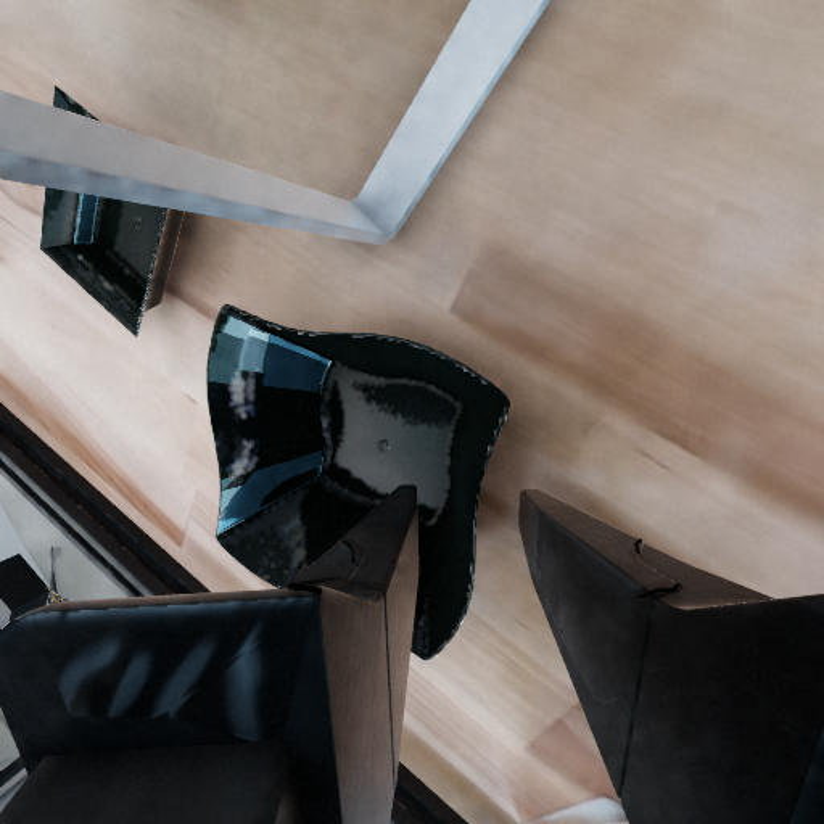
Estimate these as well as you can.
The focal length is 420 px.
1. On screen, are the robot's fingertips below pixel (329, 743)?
no
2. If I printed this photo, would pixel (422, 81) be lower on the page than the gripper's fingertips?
no
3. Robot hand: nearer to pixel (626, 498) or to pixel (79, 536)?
pixel (626, 498)
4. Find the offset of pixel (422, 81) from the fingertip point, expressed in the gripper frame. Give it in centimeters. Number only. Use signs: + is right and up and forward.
-1.2, 10.8, 3.7
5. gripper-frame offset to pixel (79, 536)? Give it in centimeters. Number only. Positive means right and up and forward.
-19.7, -7.5, 10.0
